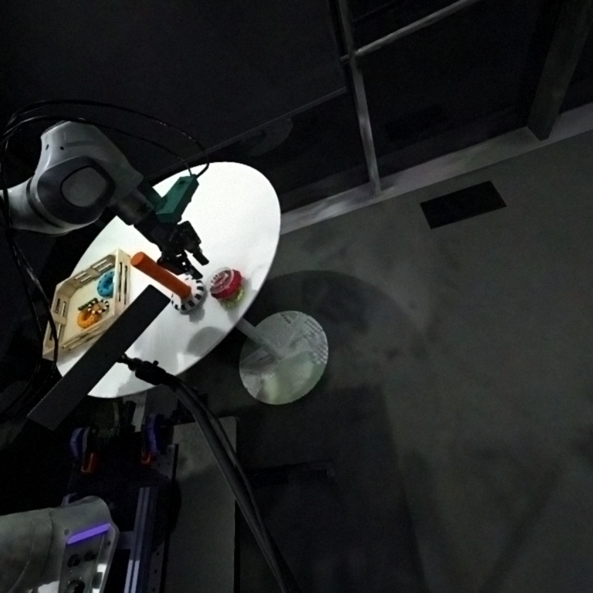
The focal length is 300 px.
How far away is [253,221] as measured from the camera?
908mm

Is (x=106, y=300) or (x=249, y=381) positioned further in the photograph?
(x=249, y=381)

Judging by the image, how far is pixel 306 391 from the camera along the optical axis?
5.514 ft

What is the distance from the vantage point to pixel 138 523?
0.59 metres

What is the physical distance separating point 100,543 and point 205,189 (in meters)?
1.02

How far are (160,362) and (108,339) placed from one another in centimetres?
49.6

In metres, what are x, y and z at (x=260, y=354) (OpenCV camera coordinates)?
(-0.231, 0.370, 1.908)

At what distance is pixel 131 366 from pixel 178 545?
450 mm

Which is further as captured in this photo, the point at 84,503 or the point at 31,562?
the point at 84,503

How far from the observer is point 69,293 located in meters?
1.08

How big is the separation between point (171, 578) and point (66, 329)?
2.682ft

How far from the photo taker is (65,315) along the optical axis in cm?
103.5

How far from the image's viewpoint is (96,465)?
0.72 meters

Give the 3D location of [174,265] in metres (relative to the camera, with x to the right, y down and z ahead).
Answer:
(-0.254, -0.065, 0.621)

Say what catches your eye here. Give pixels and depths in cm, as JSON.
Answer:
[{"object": "orange post", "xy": [184, 302], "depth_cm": 81.1}]

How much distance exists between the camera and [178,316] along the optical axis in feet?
2.74

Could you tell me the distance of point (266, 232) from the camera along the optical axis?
2.833 feet

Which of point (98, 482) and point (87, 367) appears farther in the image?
point (98, 482)
